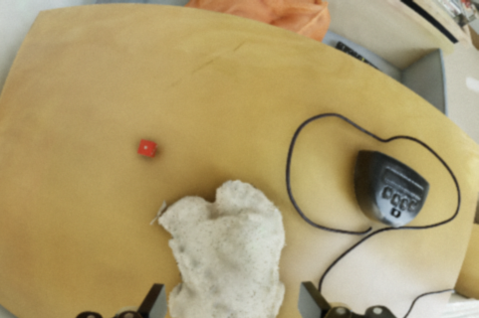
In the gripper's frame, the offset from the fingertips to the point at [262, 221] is 2 cm to the right, 4 cm up and 3 cm forward.
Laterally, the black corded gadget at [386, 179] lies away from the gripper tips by 15 cm to the right.
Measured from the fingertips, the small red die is 14 cm away.
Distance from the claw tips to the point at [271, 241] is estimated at 5 cm.
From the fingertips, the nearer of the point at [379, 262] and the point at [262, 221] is the point at [262, 221].
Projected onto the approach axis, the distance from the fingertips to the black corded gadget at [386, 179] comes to 4 cm.
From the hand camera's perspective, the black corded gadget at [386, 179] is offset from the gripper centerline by 8 cm up.
